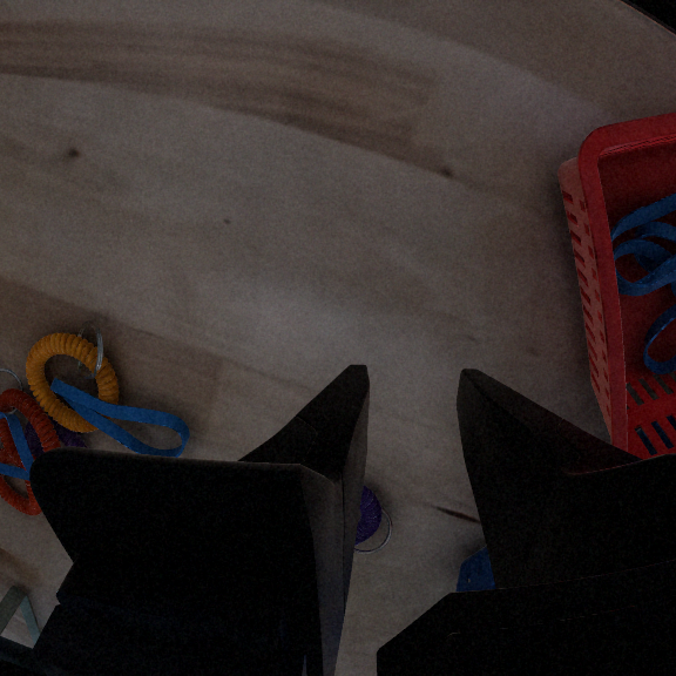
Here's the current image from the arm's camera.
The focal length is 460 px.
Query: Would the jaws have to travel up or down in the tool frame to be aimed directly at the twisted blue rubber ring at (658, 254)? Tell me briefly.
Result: Shift up.
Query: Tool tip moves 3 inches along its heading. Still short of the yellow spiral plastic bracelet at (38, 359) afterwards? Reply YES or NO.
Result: NO
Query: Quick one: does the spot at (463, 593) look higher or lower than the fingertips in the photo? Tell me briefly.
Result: The spot at (463, 593) is lower in the photo.
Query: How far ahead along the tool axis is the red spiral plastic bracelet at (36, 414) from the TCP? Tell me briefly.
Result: The red spiral plastic bracelet at (36, 414) is 2.2 inches ahead.
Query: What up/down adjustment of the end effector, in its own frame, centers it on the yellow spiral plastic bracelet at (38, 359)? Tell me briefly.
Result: Go 0.9 inches down.
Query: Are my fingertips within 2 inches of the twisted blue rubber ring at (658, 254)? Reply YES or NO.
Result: NO
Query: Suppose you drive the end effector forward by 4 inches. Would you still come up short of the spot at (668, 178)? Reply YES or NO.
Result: NO
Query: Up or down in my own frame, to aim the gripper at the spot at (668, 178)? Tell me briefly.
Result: It's up.
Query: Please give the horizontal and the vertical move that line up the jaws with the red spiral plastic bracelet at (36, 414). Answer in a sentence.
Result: Move 6.6 inches to the left and 2.0 inches down to align with the red spiral plastic bracelet at (36, 414).
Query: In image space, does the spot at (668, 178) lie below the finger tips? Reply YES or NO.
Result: NO.
